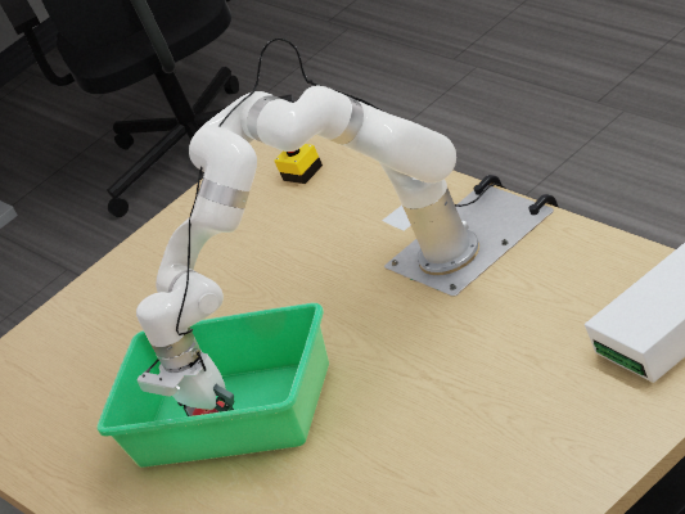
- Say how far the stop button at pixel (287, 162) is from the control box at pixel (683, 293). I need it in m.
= 1.16
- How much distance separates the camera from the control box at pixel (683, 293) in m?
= 4.07
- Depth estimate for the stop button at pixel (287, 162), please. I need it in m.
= 4.94
